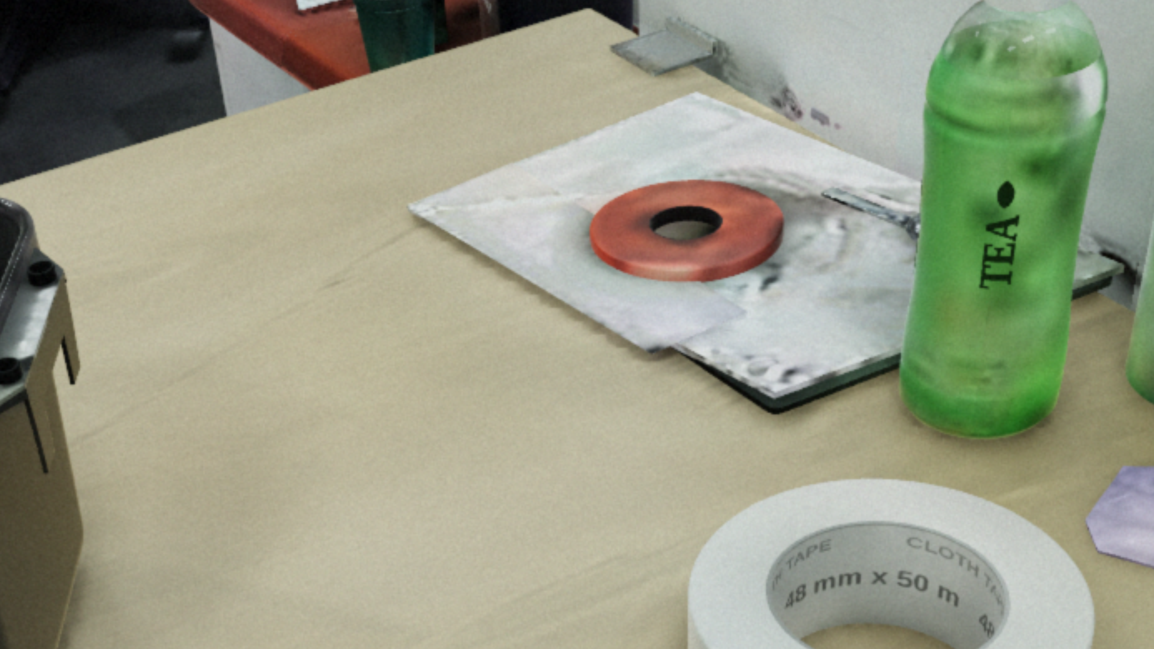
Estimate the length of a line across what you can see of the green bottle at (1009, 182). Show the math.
Actual size ≈ 6.3 cm
Edge pixels: (922, 168), (1087, 195)
Size in the image = √((1087 - 922)² + (195 - 168)²) = 167 px
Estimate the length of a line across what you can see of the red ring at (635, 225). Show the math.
Actual size ≈ 9.8 cm
Edge pixels: (589, 231), (783, 231)
Size in the image = 783 - 589 = 194 px
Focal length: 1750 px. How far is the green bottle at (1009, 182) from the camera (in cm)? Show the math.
Distance = focal length × actual size / size in the image = 1750 × 6.3 / 167 = 66.0 cm
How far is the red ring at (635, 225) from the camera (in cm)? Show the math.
Distance = focal length × actual size / size in the image = 1750 × 9.8 / 194 = 88.4 cm
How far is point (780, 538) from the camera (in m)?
0.638
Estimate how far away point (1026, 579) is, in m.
0.604
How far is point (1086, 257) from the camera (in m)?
0.843
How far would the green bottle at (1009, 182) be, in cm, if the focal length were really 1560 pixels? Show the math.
Distance = focal length × actual size / size in the image = 1560 × 6.3 / 167 = 58.9 cm
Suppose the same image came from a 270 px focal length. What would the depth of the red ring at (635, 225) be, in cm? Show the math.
Distance = focal length × actual size / size in the image = 270 × 9.8 / 194 = 13.6 cm
